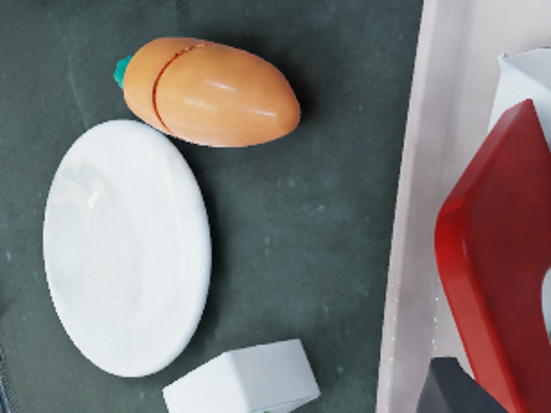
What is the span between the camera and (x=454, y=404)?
14.1 cm

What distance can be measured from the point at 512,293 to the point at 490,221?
17mm

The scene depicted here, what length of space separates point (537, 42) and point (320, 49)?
0.083m

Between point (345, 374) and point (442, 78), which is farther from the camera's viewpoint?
point (345, 374)

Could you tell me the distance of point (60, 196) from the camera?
0.453 m

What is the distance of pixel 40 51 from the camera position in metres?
0.476

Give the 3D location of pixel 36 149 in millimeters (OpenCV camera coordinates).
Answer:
(-104, -25, 480)

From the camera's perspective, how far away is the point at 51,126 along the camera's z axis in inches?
18.59

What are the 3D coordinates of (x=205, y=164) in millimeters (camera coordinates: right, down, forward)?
(-26, -16, 406)

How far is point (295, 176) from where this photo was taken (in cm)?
37.5

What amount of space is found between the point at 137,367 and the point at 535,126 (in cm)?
20.5

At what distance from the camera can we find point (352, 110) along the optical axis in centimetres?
35.7

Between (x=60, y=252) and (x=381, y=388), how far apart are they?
0.575ft

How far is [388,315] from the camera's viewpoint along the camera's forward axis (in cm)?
33.4

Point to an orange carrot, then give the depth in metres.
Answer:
[153, 54], 0.375 metres

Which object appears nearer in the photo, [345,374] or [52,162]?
[345,374]

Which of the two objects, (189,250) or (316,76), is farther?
(189,250)

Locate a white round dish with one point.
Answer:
[117, 302]

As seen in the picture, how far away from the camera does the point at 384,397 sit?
1.101 feet
